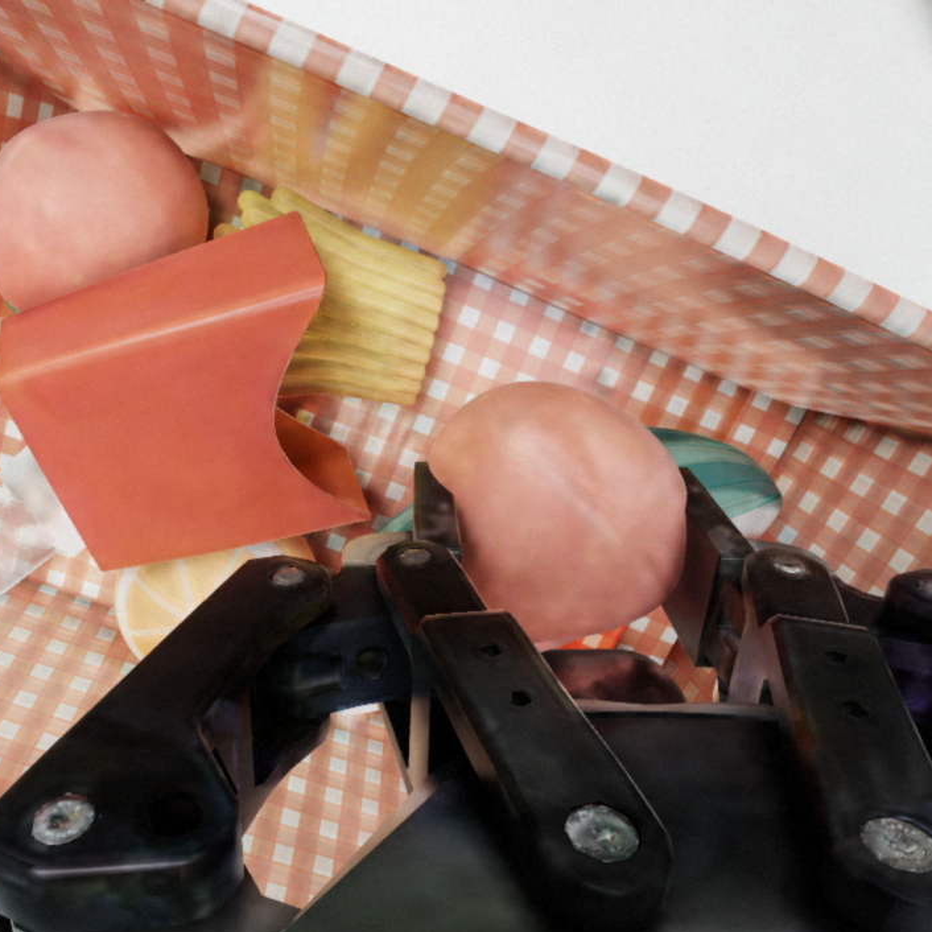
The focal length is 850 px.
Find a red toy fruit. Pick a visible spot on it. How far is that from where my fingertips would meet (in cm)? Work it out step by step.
Where the fingertips would meet: pixel (543, 507), depth ≈ 17.0 cm
Red toy fruit: pixel (520, 454), depth ≈ 14.1 cm
Forward = object depth - fingertip depth = 14.1 - 17.0 = -2.9 cm
Right of the fingertips ≈ -0.9 cm
Down from the fingertips ≈ -0.9 cm
Distance = √(forward² + right² + down²) = √((-2.9)² + (-0.9)² + (-0.9)²) = 3.2 cm
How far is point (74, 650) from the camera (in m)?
0.239
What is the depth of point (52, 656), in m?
0.234
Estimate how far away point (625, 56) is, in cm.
21.6
